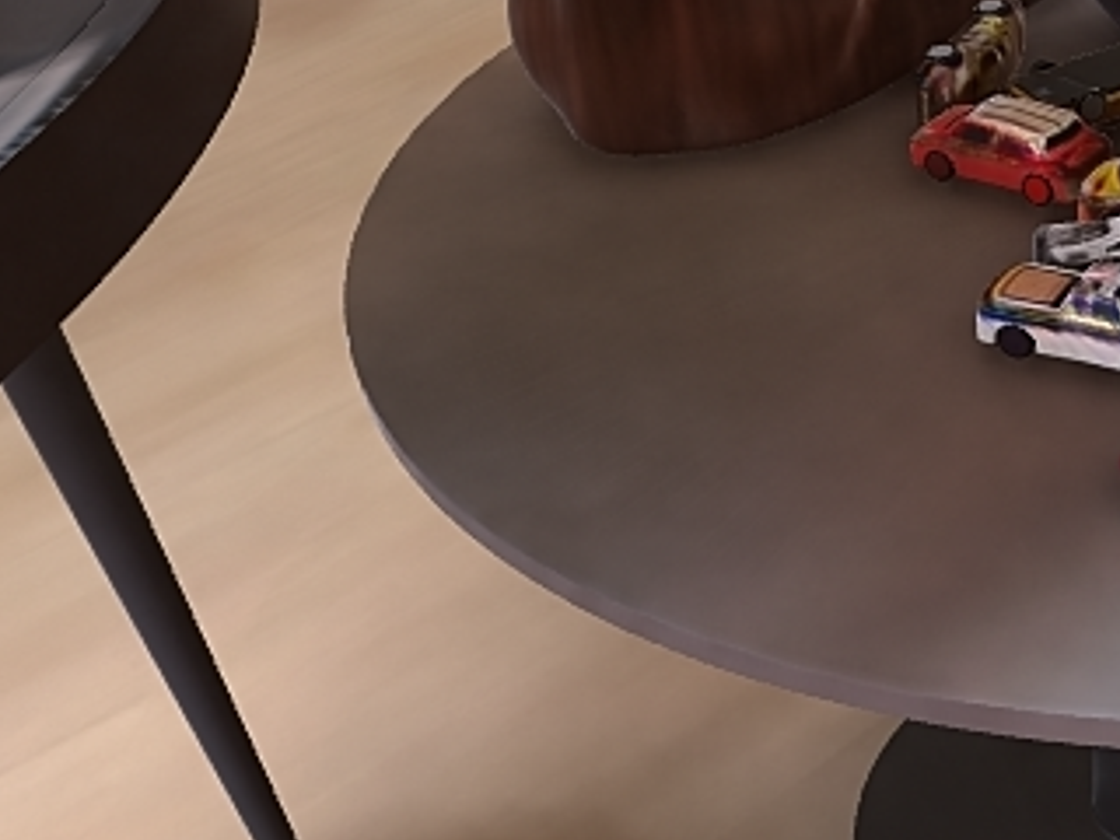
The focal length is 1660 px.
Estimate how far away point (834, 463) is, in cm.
45.4
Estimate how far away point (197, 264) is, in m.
1.486
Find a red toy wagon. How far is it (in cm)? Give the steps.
Location: (974, 141)
Opposite edges: (1002, 188), (1024, 98)
Size in pixels = √((1024 - 1002)² + (188 - 98)²) = 93 px
True size ≈ 3.0 cm
Depth = focal length × true size / size in pixels = 1660 × 3.0 / 93 = 53.5 cm
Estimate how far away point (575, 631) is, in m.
1.022
